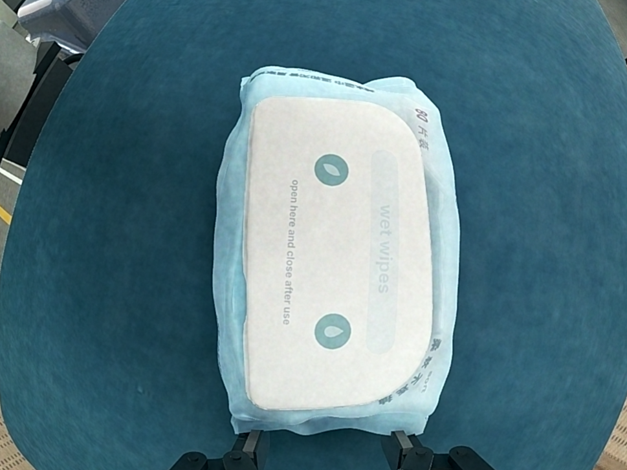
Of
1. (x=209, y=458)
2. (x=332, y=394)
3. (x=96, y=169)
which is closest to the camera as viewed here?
(x=332, y=394)

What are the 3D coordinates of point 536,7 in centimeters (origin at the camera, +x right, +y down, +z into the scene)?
(28.9, -29.4, 20.6)

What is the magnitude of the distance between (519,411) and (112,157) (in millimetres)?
378

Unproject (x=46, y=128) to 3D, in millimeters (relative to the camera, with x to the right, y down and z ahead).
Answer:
(-274, -108, 189)

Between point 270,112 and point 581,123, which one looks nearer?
point 270,112

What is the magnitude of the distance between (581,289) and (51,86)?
60.2 cm

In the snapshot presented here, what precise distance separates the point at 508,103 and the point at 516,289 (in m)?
0.15

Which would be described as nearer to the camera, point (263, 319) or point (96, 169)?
point (263, 319)

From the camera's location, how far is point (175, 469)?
8.1cm

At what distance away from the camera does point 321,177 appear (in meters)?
0.10

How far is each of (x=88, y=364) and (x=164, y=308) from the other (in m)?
0.10

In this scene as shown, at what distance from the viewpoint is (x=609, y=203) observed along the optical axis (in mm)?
175

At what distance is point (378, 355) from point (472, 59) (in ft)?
0.81

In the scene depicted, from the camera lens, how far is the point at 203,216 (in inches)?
6.92

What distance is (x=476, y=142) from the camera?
18.1cm

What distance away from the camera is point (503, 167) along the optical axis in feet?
0.59

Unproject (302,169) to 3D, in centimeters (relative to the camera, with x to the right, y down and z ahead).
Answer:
(-0.4, -2.4, 10.1)

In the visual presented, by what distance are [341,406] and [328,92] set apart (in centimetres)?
12.8

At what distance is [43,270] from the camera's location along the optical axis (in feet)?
0.56

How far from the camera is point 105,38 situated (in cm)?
20.1

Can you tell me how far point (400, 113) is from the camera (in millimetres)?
114

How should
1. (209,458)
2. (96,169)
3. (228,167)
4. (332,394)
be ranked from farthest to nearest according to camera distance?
1. (96,169)
2. (209,458)
3. (228,167)
4. (332,394)

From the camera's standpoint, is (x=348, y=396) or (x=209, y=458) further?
(x=209, y=458)
